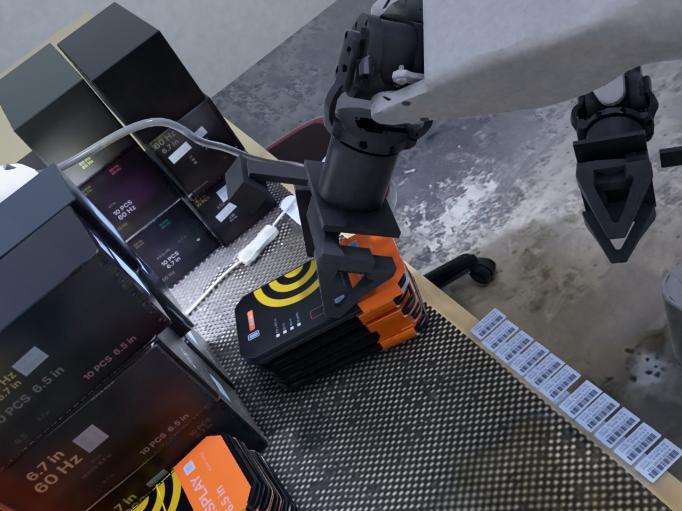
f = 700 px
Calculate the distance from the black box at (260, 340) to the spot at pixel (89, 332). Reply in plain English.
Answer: roughly 16.6 cm
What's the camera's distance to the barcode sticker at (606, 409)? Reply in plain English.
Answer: About 55.8 cm from the camera.
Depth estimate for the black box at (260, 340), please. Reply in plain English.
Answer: Looks like 64.5 cm.
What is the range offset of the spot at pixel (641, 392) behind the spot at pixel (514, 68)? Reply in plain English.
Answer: Close to 88.7 cm.
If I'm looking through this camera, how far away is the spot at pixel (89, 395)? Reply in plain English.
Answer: 54.9 cm.
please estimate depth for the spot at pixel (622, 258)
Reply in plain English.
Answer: Roughly 66.0 cm from the viewpoint.
